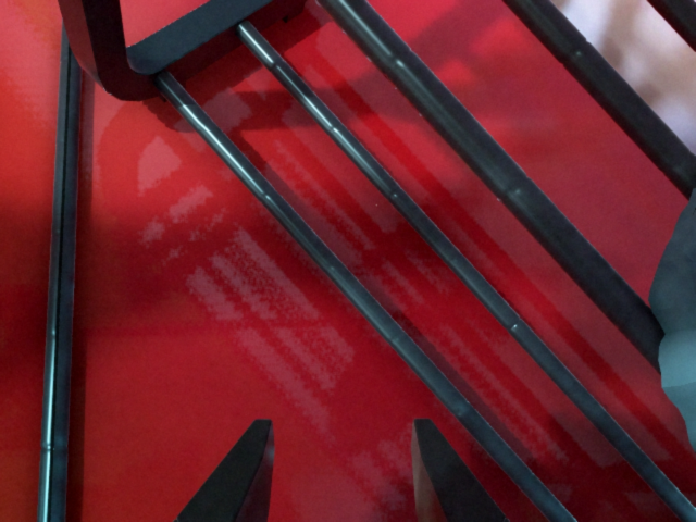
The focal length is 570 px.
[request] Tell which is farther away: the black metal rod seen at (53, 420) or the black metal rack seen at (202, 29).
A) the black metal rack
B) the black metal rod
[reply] A
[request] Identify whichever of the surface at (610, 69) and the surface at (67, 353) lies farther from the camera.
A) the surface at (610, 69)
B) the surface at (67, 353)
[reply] B
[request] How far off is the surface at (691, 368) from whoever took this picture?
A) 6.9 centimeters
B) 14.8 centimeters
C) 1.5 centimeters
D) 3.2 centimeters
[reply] B
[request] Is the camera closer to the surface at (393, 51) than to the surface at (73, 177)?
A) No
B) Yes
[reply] B
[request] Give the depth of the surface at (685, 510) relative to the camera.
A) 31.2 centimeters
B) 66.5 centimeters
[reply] A
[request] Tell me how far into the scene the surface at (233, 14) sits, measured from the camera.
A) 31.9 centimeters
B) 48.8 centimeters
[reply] A
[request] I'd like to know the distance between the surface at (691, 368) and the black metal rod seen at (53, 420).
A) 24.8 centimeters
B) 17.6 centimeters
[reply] A
